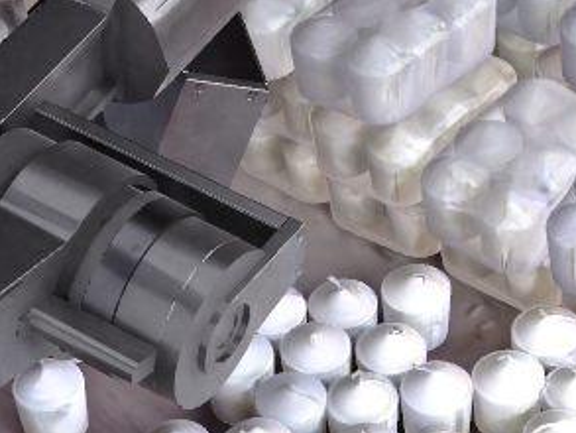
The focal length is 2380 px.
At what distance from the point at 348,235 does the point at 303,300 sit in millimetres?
100

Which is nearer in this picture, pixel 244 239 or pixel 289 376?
pixel 244 239

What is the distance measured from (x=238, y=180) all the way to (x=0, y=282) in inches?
23.53

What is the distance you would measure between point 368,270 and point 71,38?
1.470 feet

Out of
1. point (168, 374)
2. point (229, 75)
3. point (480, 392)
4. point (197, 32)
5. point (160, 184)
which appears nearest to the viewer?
point (168, 374)

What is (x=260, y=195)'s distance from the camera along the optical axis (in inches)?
55.74

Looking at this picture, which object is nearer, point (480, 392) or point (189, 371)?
point (189, 371)

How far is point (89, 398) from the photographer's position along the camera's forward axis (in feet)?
4.281

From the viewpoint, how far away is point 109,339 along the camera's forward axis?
2.791 feet

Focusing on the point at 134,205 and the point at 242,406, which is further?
the point at 242,406

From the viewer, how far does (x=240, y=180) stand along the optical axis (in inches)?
56.20

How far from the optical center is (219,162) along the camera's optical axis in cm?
115.3

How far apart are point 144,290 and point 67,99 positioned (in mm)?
141

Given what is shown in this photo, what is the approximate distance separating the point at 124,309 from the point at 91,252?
0.080 feet

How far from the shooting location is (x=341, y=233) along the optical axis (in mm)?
1386

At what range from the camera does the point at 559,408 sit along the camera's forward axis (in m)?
1.228

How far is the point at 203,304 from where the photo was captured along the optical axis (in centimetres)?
85.1

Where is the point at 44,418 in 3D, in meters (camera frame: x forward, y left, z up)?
(1.257, 0.128, -0.106)

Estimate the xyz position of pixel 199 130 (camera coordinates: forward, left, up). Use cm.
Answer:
(113.7, 4.2, 4.1)

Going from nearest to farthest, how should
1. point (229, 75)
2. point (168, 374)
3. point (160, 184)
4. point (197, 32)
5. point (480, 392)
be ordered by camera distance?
point (168, 374) < point (160, 184) < point (197, 32) < point (229, 75) < point (480, 392)

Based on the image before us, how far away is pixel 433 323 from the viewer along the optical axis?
1.293 metres

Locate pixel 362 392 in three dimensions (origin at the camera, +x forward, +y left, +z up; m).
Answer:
(1.231, -0.039, -0.091)

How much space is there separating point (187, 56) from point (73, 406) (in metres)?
0.333
